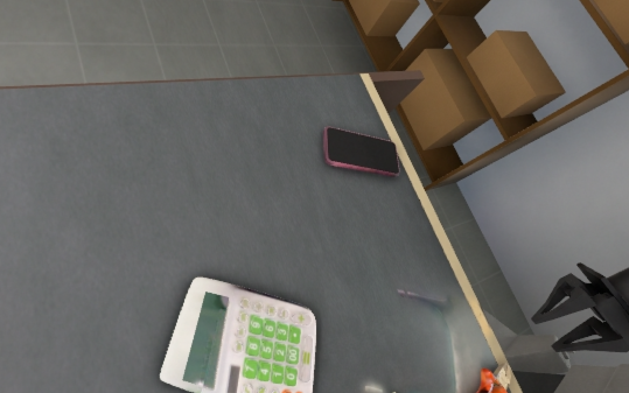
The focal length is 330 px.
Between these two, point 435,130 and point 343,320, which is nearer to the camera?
point 343,320

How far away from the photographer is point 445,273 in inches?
23.35

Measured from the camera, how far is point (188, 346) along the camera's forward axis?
369 mm

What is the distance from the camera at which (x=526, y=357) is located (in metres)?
1.247

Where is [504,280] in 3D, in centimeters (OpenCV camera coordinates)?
(119.8, 53.1, 216.3)

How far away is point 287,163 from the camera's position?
545 mm

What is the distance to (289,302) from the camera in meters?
0.438

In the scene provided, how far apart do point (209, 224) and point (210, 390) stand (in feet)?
0.659

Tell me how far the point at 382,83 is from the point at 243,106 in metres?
0.371

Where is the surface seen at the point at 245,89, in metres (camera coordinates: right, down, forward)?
(-0.118, -0.184, 0.568)

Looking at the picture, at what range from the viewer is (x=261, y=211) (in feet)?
1.620

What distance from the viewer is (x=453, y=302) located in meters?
0.576

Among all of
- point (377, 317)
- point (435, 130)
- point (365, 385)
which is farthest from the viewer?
point (435, 130)

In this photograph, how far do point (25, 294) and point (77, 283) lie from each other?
0.048 metres

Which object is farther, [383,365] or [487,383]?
[487,383]

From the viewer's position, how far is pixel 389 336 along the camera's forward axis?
19.78 inches

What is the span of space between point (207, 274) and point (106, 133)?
23.7 centimetres
